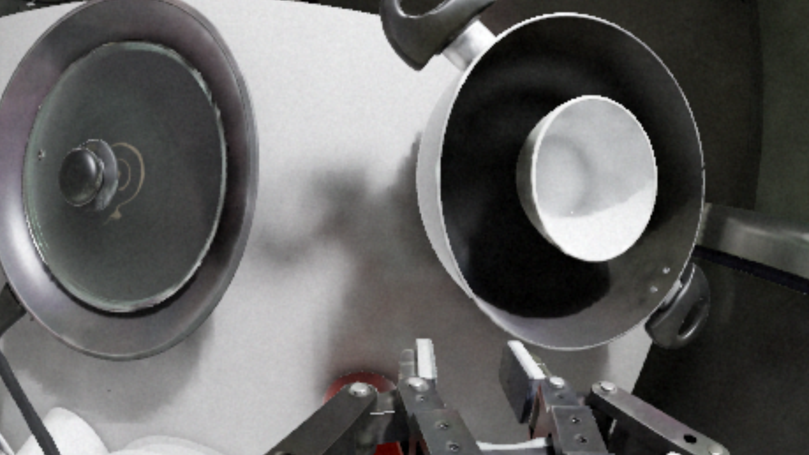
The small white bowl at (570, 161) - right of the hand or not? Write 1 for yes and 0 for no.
1
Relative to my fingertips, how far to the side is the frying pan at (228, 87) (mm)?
Left 168 mm
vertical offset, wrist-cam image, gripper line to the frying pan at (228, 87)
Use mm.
Up 162 mm
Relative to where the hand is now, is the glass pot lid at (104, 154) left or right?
Left
